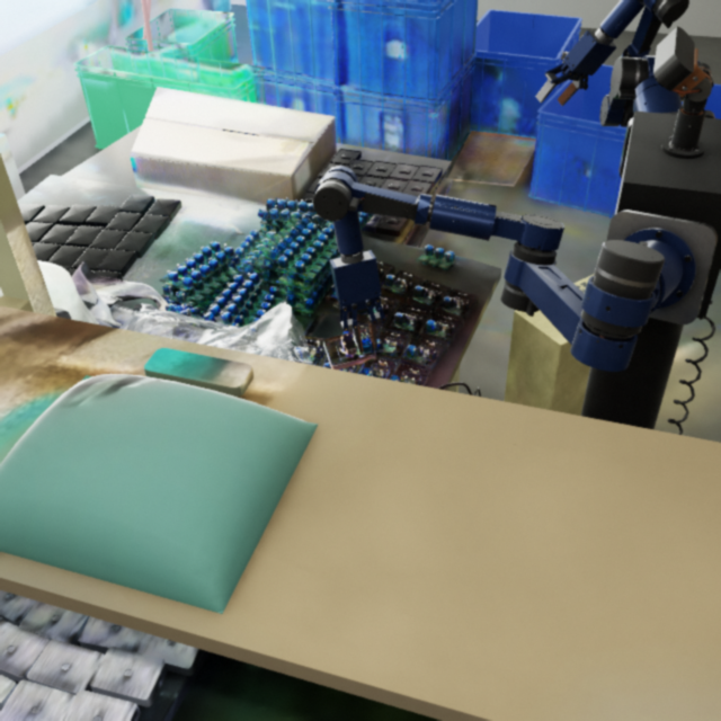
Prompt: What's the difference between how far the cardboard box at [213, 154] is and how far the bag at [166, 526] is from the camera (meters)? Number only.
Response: 1.49

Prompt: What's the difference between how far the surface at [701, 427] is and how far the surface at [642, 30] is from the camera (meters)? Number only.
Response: 0.89

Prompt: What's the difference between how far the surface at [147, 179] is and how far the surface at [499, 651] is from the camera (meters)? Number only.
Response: 1.58

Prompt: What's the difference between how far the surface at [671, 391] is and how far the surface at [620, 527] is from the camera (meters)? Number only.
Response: 1.84

